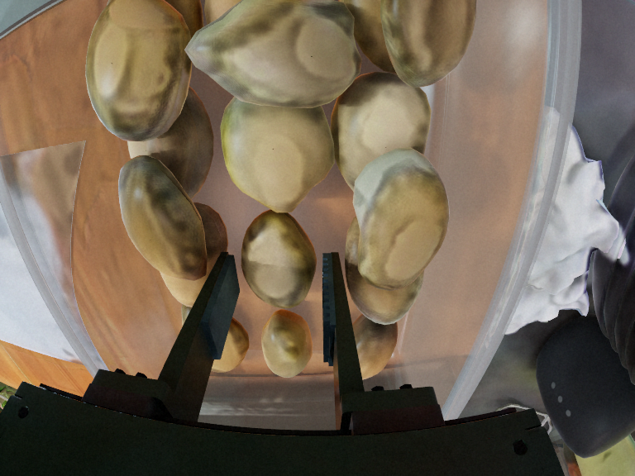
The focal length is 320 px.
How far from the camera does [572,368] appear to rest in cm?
20.7

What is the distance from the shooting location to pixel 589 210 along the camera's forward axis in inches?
6.00

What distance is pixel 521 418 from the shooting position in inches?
2.43

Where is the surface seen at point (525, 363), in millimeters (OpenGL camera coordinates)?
(227, -137, -281)

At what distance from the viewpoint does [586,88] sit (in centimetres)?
14.5

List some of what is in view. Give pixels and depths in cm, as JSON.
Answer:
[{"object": "shellfish", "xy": [273, 237], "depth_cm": 13.6}]

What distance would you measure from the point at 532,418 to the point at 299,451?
60 mm

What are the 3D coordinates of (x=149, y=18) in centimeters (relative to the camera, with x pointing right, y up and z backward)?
(-5.4, 7.1, -7.7)

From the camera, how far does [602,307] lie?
15.7 centimetres

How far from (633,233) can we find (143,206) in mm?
248

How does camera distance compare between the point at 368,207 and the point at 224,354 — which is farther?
the point at 224,354

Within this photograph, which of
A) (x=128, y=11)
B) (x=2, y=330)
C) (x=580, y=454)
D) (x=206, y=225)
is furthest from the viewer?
(x=2, y=330)

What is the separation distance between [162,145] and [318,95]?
6.4 centimetres

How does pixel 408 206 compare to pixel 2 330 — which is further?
pixel 2 330

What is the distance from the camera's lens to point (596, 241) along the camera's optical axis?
5.92 inches

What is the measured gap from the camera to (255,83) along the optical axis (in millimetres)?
81

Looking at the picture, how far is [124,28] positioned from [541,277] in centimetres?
25.9

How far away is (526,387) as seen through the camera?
1.011ft
